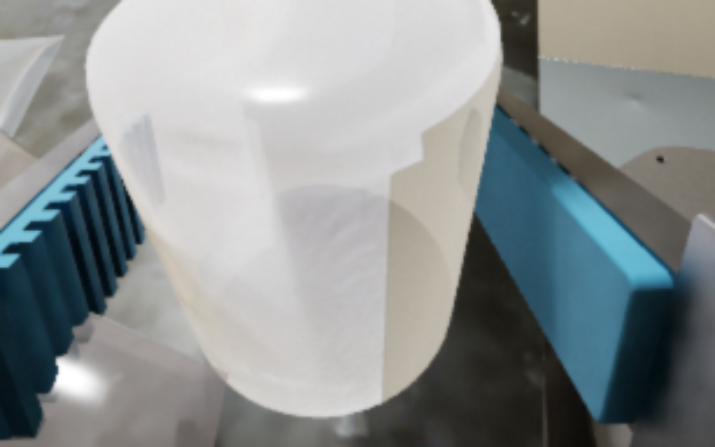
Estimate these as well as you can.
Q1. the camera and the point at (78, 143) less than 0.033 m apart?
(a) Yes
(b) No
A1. (b) No

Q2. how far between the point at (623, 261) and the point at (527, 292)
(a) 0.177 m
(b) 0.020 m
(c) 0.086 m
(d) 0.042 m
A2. (b) 0.020 m

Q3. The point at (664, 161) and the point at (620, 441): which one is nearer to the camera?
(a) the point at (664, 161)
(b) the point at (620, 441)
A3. (b) the point at (620, 441)

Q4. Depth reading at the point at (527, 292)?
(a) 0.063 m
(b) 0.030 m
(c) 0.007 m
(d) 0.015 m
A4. (a) 0.063 m

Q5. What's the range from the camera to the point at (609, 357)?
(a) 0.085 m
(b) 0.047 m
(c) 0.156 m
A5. (b) 0.047 m

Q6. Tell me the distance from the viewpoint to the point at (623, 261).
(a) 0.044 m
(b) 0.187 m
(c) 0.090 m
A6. (a) 0.044 m

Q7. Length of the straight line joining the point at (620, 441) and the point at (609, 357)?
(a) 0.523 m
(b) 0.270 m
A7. (a) 0.523 m

